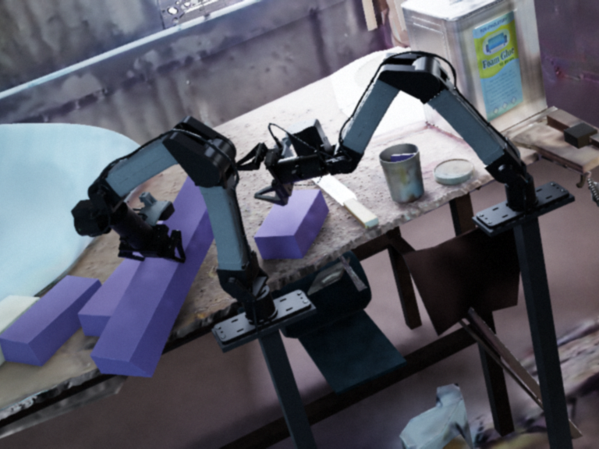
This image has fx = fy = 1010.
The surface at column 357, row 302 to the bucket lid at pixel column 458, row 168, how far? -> Approximately 62 centimetres.
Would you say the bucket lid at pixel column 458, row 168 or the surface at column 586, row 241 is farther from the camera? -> The surface at column 586, row 241 is more distant.
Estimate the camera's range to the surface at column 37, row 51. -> Looks like 314 centimetres.
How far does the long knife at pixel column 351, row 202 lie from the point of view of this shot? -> Estimated at 239 centimetres.
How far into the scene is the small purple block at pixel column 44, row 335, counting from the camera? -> Estimated at 217 centimetres.
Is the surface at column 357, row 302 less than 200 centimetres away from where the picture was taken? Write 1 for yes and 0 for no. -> 0
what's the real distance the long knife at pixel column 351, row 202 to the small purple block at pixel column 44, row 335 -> About 76 centimetres, straight-line.
